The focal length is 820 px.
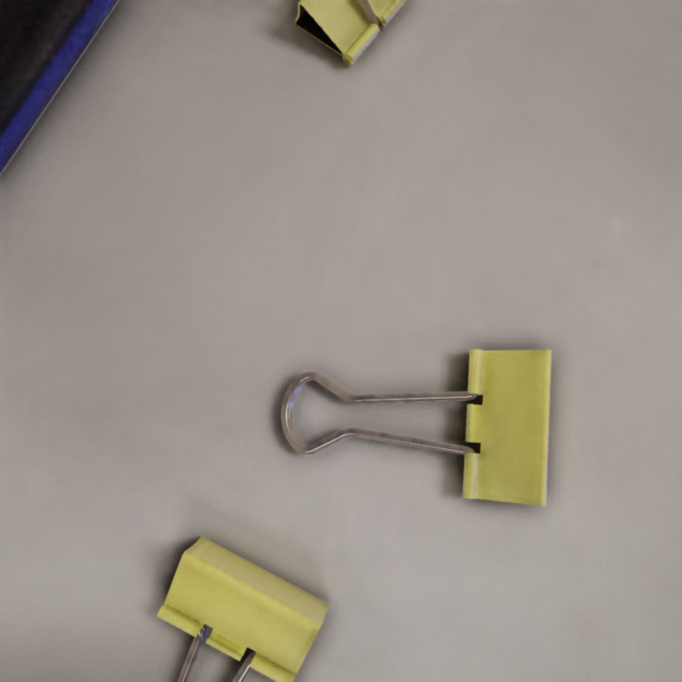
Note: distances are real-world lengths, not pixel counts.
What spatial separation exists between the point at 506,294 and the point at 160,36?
8.5 centimetres

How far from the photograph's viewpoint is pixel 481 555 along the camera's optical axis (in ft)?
0.480

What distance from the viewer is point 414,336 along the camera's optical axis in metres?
0.152

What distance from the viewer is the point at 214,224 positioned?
15.7 centimetres

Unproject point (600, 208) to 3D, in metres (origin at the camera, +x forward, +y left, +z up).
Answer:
(0.153, -0.048, 0.025)

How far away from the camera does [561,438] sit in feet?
0.486

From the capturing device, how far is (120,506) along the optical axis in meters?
0.151

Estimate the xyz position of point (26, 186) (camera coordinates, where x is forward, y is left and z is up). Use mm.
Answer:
(160, 61, 30)

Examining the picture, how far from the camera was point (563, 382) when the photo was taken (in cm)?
14.9

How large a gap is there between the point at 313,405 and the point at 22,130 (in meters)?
0.073

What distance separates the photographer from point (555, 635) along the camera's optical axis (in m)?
0.144

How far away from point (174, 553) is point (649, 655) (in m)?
0.086

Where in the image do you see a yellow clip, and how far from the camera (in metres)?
(514,459), 0.140 metres

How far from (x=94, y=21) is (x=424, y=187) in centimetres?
6.8

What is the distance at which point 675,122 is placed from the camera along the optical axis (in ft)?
0.506
